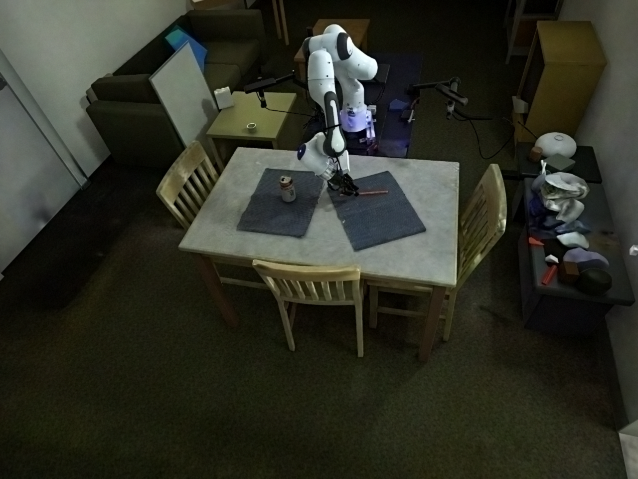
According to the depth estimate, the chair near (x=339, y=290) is 1.67 m from the camera.
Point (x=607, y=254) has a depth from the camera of 1.92 m.
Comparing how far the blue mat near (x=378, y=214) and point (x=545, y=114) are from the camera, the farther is point (x=545, y=114).
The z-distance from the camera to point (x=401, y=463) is 1.82 m.
